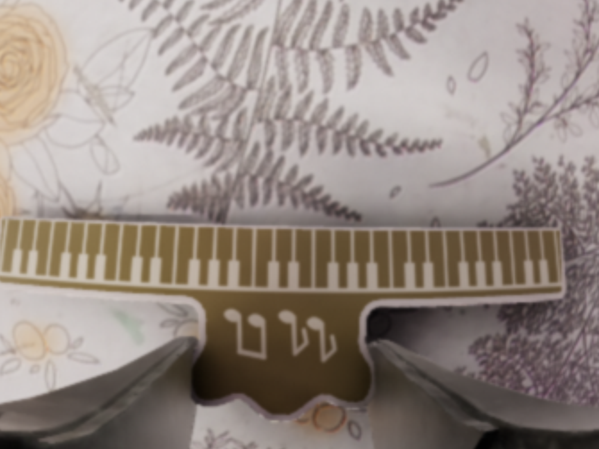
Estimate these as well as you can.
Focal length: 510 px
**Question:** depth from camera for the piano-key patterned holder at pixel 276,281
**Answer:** 11.7 centimetres.

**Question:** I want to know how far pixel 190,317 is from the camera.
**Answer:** 13.4 centimetres.

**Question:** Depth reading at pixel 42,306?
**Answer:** 13.4 centimetres.

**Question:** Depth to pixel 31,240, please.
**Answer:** 11.5 centimetres.

